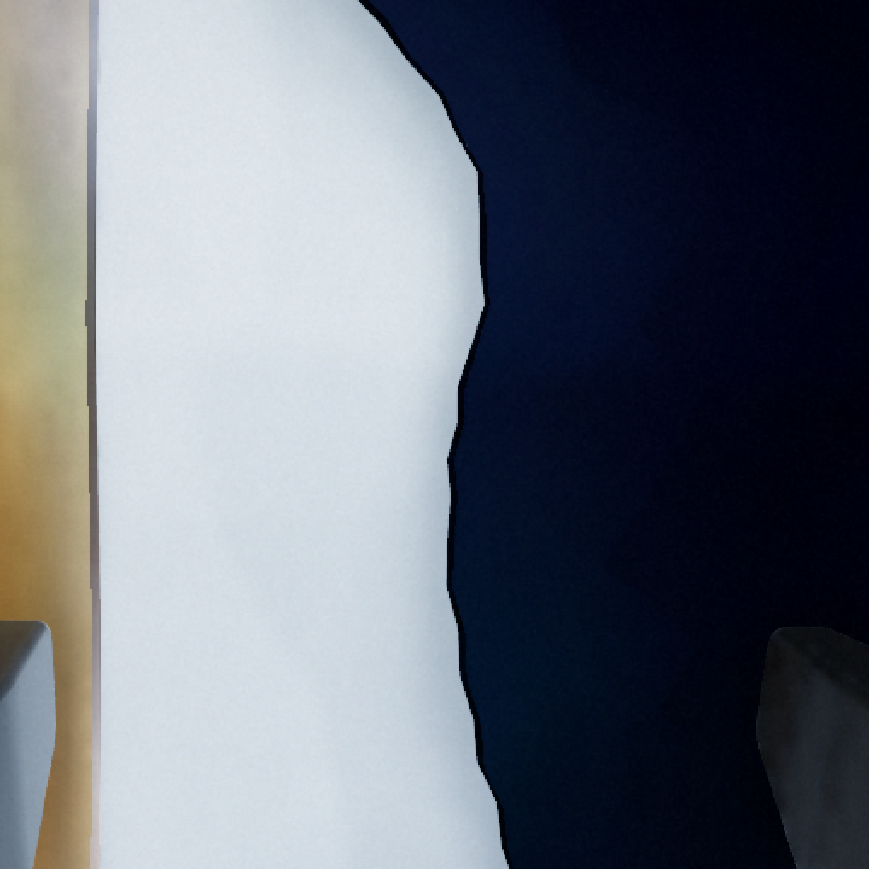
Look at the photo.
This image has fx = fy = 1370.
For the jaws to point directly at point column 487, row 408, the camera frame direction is up.
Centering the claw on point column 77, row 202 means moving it 2.9 cm left and 3.3 cm up.
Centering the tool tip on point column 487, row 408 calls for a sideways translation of 0.8 cm right.
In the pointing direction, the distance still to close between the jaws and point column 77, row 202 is 3.0 cm.
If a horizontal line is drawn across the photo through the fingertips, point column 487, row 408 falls above it.
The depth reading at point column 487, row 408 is 12.0 cm.
